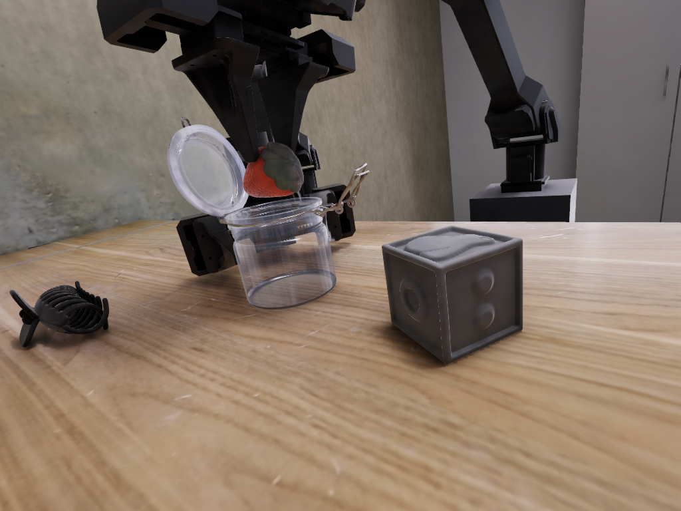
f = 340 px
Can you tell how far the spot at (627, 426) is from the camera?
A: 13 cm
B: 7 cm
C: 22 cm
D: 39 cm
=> A
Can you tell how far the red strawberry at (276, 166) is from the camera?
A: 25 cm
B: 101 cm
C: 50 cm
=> A
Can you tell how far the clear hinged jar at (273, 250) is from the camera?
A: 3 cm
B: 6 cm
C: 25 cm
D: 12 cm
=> C
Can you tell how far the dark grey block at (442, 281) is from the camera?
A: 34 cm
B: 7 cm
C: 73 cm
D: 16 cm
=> D
